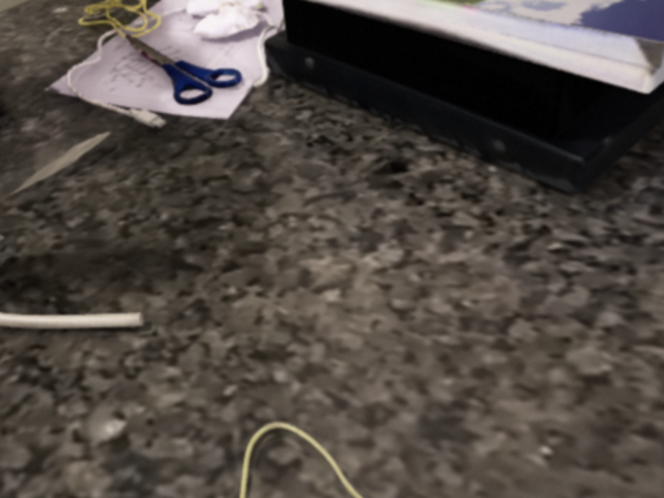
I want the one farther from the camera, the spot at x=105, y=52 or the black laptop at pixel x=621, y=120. the spot at x=105, y=52
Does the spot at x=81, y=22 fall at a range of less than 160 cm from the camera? yes
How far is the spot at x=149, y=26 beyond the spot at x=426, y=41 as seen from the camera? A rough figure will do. 20 cm
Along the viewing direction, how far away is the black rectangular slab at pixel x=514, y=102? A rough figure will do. 45 cm
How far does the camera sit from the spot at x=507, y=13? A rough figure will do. 42 cm
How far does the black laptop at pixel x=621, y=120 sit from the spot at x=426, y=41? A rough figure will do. 12 cm
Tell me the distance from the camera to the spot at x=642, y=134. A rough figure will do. 48 cm
